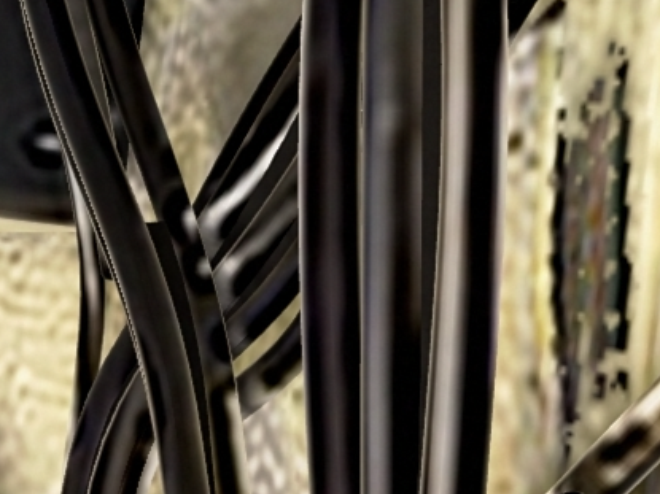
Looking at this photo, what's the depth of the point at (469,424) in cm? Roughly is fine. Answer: Roughly 10 cm from the viewpoint.
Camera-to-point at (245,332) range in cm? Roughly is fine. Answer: About 21 cm from the camera.
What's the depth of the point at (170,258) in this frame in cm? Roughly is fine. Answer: About 20 cm.
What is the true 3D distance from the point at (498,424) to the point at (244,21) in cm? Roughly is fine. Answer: The distance is about 6 cm.
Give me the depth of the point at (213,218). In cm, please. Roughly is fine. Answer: 21 cm from the camera.
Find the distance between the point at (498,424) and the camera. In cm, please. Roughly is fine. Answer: Looks like 19 cm.
